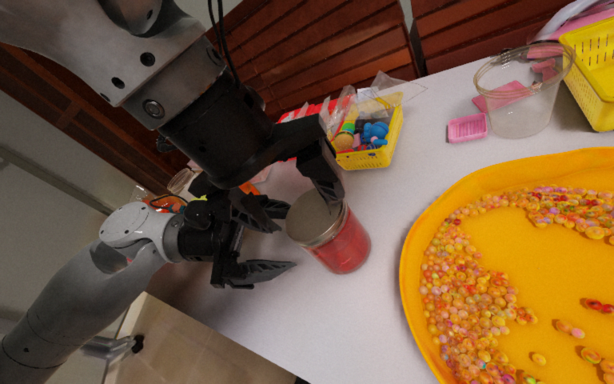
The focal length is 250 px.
the empty clear tub @ 524,75 distance from the plastic bag @ 404,89 (m) = 0.156
more distant: the orange bowl @ 545,280 or the plastic bag @ 404,89 = plastic bag
the empty clear tub @ 524,75 depth (from camera) (m) = 0.327
the empty clear tub @ 524,75 major axis length (m) = 0.106
sensor-to-glass jar @ 350,234 distance (m) = 0.298
